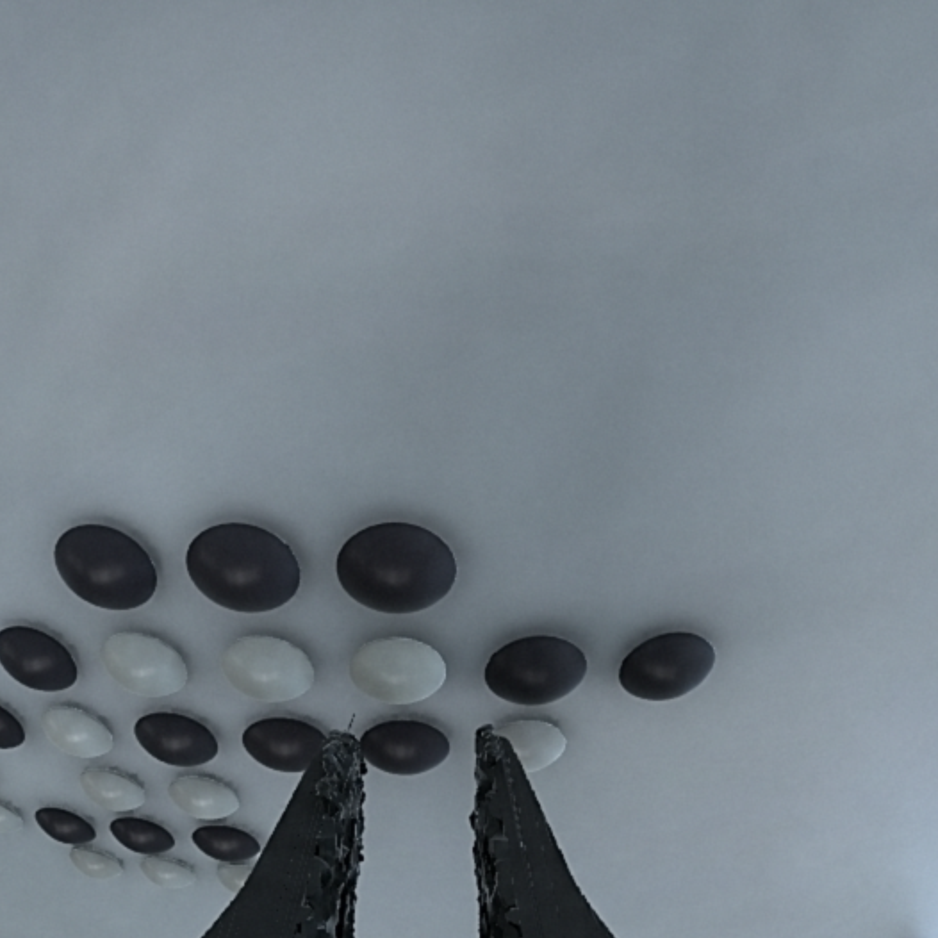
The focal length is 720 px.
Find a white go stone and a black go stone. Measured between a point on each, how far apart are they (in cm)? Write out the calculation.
White go stone: pixel (380, 680), depth ≈ 12.0 cm
Black go stone: pixel (273, 735), depth ≈ 13.4 cm
Gap across the image ≈ 2.6 cm
Depth gap = 13.4 − 12.0 = 1.4 cm
Total distance = √(gap across the image² + depth gap²) = √(2.6² + 1.4²) = 3.0 cm
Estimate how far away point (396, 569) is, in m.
0.104
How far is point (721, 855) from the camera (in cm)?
18.6
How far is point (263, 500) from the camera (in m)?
0.102
